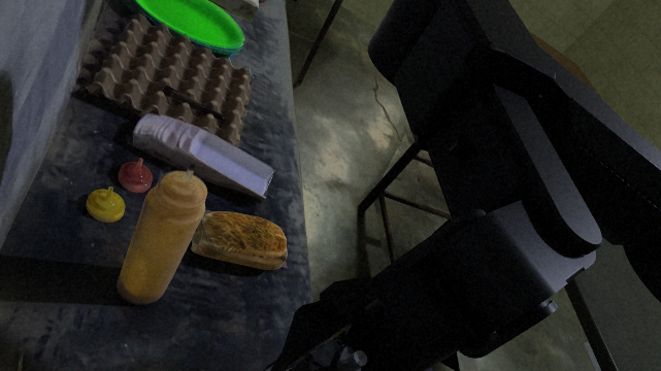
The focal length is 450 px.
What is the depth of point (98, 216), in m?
0.703
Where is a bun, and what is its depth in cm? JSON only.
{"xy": [268, 238], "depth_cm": 79.4}
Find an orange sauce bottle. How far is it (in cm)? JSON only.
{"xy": [144, 253], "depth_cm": 57.5}
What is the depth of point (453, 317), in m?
0.275
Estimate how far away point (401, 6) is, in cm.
41.9
